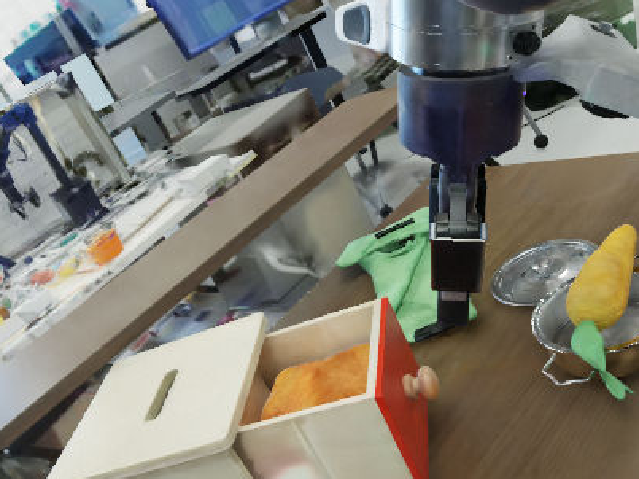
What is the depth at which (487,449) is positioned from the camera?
1.554 feet

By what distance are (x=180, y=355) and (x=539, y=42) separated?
1.148ft

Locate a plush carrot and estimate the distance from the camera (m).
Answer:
[595,287], 0.475 m

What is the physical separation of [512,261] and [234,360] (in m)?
0.297

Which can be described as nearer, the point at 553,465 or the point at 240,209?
the point at 553,465

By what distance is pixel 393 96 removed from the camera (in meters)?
0.866

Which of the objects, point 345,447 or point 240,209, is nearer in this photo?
point 345,447

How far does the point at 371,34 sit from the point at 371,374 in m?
0.211

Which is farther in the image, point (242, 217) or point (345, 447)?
point (242, 217)

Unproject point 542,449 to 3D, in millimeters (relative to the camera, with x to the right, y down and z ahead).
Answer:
(146, 138, 452)

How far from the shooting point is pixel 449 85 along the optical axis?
0.390 metres

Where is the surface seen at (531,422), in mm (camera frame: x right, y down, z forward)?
(147, 127, 477)

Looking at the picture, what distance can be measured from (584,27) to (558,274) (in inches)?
9.51

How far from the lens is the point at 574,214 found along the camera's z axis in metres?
0.688

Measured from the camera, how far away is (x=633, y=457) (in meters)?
0.416

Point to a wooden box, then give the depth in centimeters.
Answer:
(197, 452), 43.3 centimeters

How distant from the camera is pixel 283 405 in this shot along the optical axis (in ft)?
1.643

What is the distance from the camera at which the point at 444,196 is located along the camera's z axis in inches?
16.40

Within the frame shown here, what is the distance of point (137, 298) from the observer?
0.661 metres
